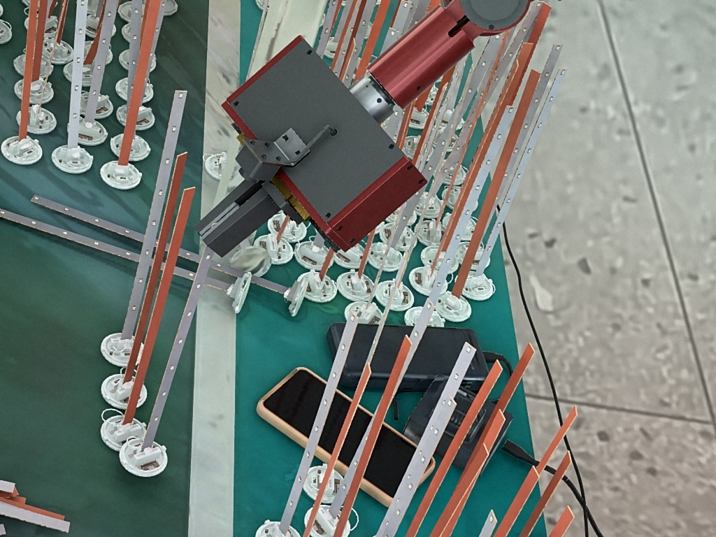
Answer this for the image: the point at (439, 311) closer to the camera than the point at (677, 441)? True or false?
true
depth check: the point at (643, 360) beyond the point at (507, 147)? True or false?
true
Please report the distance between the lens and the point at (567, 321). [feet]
9.7
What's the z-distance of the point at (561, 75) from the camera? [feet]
5.4
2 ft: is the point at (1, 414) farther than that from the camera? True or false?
true
